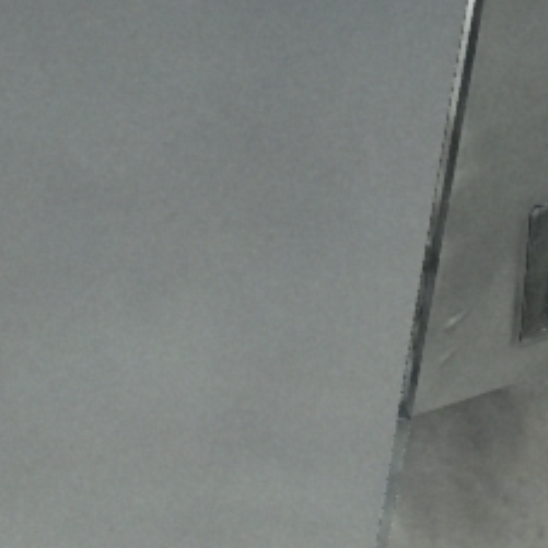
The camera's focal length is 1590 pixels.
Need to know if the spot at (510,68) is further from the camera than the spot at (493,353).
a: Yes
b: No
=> b: No
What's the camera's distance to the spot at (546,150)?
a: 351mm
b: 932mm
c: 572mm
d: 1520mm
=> b: 932mm
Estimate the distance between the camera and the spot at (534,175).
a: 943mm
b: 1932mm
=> a: 943mm
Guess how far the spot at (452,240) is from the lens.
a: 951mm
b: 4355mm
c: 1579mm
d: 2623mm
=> a: 951mm
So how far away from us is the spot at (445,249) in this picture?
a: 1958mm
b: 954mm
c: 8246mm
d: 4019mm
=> b: 954mm
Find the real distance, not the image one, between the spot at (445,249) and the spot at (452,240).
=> 8mm.
